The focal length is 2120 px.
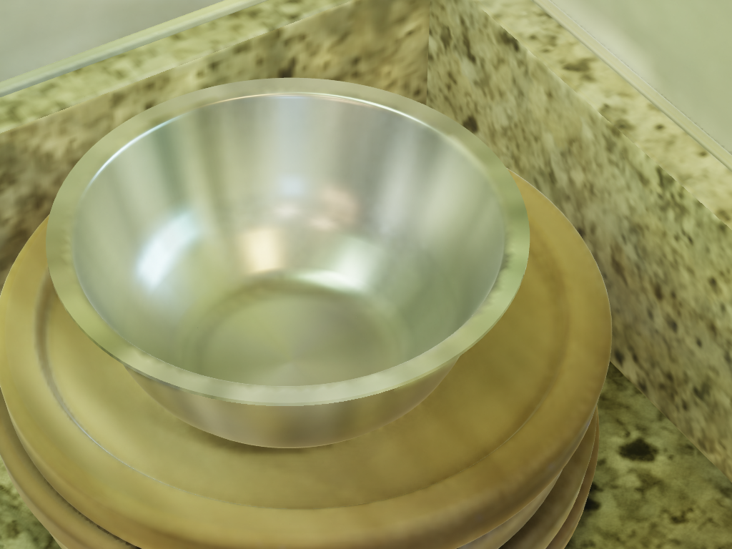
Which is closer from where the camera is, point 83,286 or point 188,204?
point 83,286

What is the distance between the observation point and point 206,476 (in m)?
0.617

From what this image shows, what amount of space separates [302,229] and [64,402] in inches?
3.74

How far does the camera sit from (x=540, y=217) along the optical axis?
0.692 metres

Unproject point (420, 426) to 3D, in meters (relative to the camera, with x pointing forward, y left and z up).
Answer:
(0.632, -0.016, -0.045)

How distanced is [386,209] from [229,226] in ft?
0.164

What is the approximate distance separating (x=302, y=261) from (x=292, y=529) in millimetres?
109

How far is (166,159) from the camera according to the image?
651mm

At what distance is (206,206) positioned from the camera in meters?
0.666

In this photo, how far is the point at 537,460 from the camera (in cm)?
61.6

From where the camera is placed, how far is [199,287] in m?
0.664

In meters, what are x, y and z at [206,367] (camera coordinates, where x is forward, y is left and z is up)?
(0.646, 0.049, -0.028)

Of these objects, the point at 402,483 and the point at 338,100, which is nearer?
the point at 402,483

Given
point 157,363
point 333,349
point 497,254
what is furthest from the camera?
point 333,349

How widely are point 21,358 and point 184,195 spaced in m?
0.071

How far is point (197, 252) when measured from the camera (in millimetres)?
665

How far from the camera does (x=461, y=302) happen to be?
0.638 metres
